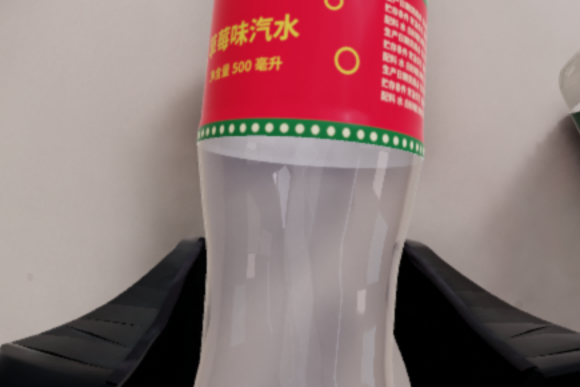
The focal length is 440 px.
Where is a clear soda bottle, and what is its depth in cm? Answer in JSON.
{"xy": [278, 219], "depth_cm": 8.6}
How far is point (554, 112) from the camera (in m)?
0.144
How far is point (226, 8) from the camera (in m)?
0.098
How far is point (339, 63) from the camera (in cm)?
8.7
